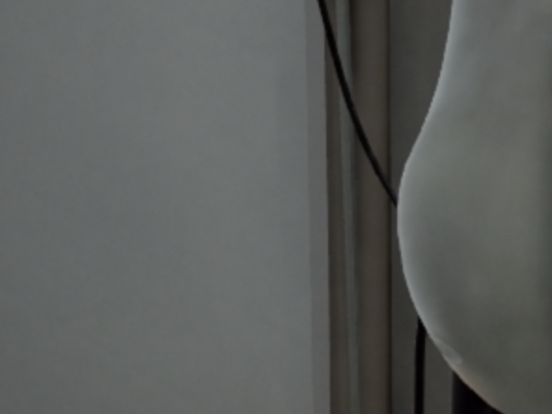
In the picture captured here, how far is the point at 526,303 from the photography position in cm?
67.0

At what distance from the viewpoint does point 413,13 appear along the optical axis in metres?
1.828

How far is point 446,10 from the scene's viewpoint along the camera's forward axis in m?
1.801

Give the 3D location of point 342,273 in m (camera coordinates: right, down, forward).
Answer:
(0.047, 0.047, 1.974)

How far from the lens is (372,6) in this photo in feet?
6.071

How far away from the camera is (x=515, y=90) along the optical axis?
67.8 centimetres

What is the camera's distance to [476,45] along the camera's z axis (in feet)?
2.293

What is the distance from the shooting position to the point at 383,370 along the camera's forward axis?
197.4cm

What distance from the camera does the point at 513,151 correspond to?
2.199 ft

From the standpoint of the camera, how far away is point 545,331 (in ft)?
2.200
